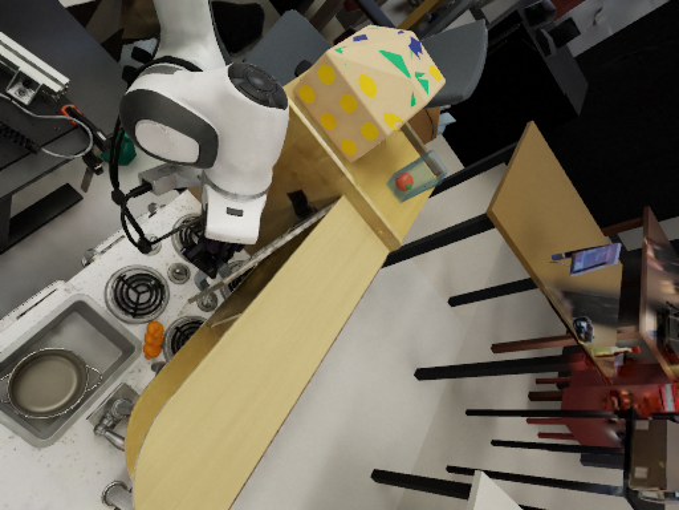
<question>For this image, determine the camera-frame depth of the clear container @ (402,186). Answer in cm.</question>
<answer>87 cm</answer>
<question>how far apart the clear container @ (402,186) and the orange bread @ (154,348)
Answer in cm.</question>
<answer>64 cm</answer>
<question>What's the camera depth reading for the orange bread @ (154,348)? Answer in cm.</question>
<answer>91 cm</answer>
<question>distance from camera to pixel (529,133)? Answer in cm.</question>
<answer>169 cm</answer>
